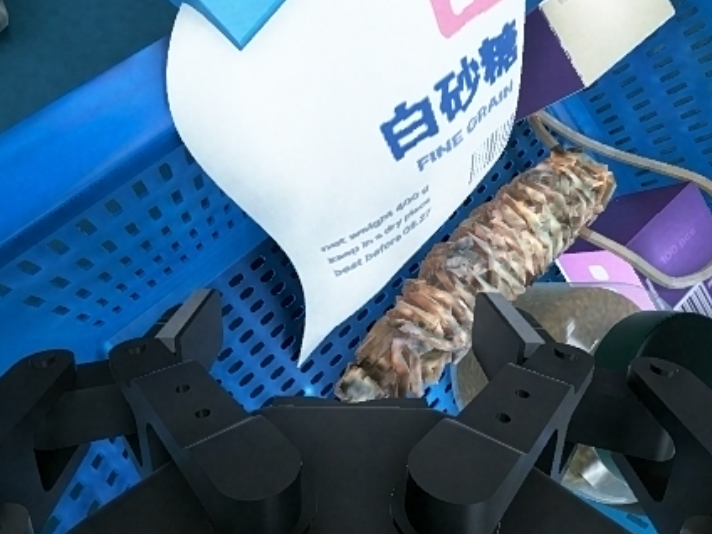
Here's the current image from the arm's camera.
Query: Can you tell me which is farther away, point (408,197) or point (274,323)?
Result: Point (274,323).
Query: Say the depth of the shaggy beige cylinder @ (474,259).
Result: Around 19.5 cm.
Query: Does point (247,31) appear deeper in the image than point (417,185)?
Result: No.
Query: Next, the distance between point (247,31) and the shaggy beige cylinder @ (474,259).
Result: Around 13.7 cm.
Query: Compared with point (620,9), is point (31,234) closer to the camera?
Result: Yes.
